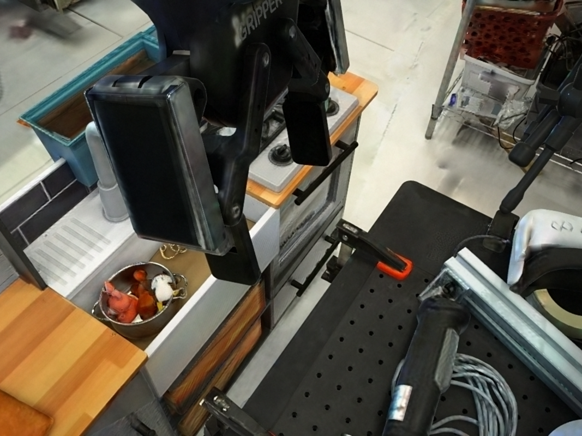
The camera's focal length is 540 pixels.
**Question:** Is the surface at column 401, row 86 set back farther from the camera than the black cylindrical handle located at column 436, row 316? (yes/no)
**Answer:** Yes

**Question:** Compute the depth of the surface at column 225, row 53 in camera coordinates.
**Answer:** 18.9 cm

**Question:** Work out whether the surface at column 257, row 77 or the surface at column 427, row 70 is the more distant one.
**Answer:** The surface at column 427, row 70

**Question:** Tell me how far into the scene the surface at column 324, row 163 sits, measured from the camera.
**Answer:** 29.5 cm

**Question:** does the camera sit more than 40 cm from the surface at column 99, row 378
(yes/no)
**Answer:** Yes

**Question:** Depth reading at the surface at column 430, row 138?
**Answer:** 186.2 cm

